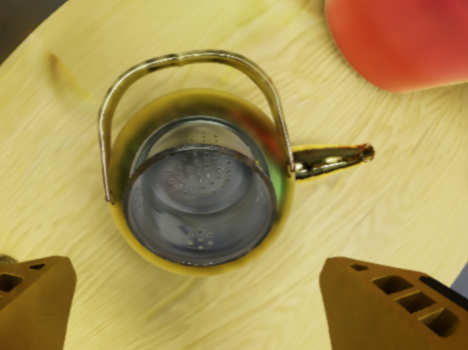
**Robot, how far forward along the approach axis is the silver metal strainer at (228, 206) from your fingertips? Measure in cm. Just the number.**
7.9

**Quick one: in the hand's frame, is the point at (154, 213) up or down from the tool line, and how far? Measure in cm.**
2.2 down

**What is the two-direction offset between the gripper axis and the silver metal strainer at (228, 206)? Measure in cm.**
2.1 to the right, 2.8 down

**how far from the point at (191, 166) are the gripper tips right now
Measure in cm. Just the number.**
8.1

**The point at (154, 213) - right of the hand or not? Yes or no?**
no

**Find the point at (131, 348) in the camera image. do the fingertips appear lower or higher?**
higher

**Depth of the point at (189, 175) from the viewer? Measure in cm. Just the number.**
16.3

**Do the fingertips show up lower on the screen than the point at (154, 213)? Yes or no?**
yes

